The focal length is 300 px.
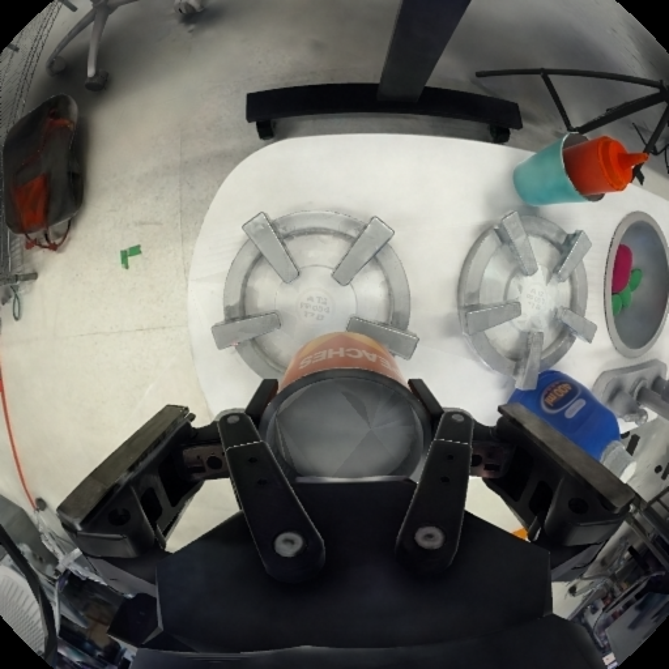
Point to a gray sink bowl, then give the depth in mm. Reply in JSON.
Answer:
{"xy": [636, 323], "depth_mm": 242}

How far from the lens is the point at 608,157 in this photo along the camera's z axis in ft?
0.314

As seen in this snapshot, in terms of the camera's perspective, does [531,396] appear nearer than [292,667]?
No

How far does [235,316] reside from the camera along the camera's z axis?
7.97 inches

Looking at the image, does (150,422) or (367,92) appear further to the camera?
(367,92)

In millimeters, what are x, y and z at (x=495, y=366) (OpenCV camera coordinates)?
(126, 25, 212)

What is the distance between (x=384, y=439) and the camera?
0.380 ft

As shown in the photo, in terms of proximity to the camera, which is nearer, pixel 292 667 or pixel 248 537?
pixel 292 667

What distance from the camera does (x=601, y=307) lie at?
210 millimetres

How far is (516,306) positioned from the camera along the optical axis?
0.613 feet

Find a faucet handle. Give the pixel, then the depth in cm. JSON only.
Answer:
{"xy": [626, 410], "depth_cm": 19.1}

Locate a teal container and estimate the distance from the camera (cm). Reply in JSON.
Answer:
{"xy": [528, 177], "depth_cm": 16.4}

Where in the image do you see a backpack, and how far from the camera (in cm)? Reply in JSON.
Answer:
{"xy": [48, 161], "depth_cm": 43.7}

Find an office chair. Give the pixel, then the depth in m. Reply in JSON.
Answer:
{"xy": [101, 85], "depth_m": 0.465}

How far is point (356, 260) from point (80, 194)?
0.865m

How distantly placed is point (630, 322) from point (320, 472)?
1.341 feet

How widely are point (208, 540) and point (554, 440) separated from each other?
3.72 inches

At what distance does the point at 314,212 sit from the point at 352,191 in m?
0.033

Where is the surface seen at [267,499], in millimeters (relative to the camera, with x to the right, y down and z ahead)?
(-14, 34, 55)

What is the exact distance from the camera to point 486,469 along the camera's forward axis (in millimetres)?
90

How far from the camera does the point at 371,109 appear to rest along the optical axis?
0.476 meters

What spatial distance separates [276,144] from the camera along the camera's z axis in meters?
0.183
